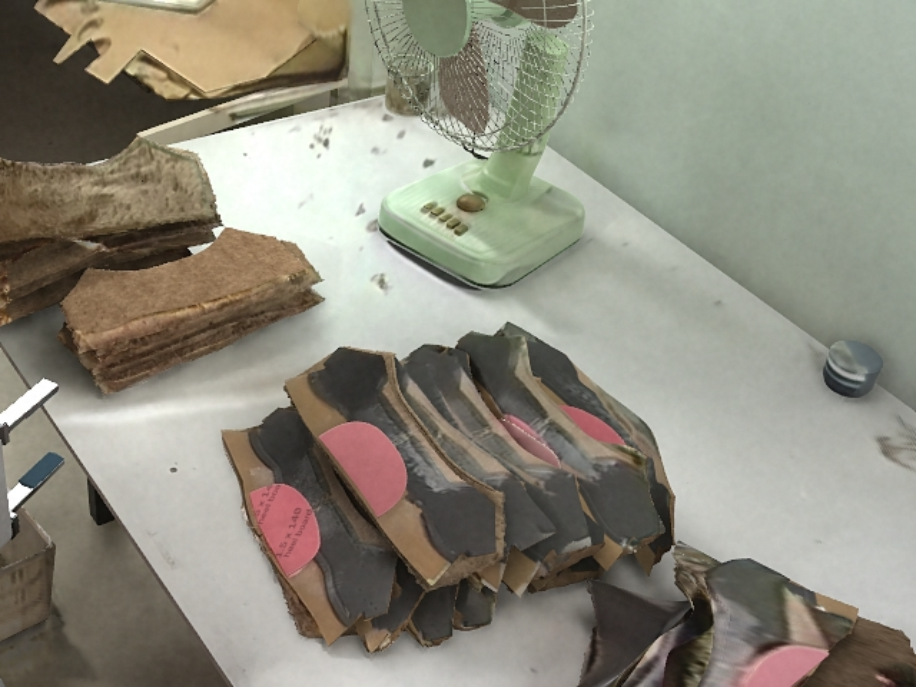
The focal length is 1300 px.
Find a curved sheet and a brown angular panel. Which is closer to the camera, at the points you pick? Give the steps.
Curved sheet: pixel (752, 620), depth ~ 135.3 cm
Brown angular panel: pixel (113, 295), depth ~ 167.7 cm
Compare the depths: 135.3 < 167.7
Answer: curved sheet
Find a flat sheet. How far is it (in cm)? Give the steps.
Pixel: (307, 495)
Edge pixels: (260, 545), (352, 502)
Size in the image = sqrt((352 - 260)**2 + (545 - 502)**2) = 102 px
Actual size ~ 11.4 cm
Distance = focal length * actual size / size in the image = 1300 * 11.4 / 102 = 145.3 cm
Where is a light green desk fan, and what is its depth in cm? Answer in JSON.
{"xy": [494, 203], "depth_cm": 198.9}
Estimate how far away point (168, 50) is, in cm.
234.1
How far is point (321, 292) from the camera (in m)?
1.866
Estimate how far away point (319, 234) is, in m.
1.984
